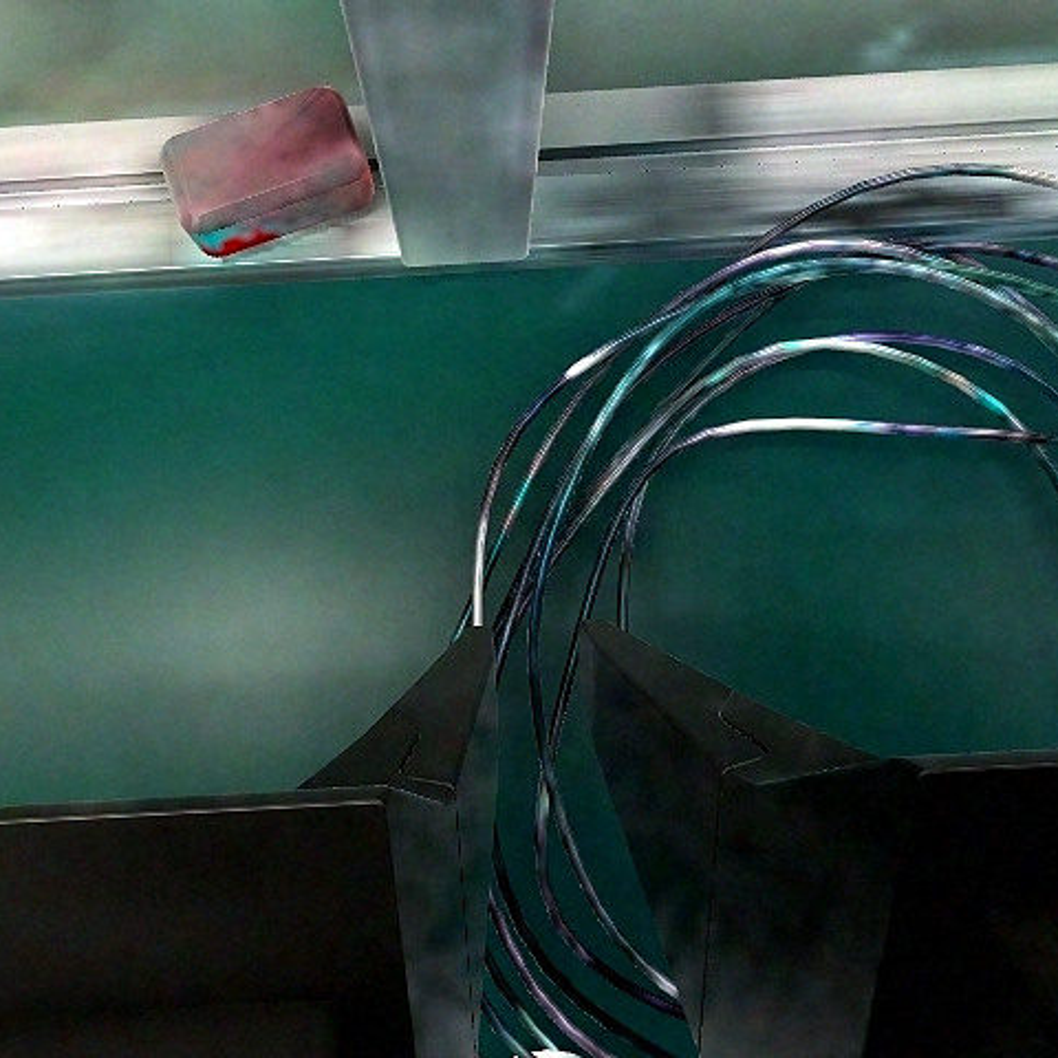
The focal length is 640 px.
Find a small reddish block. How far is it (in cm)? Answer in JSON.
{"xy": [318, 153], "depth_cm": 13.1}
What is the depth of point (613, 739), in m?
0.09
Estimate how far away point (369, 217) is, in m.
0.14
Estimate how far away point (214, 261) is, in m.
0.14
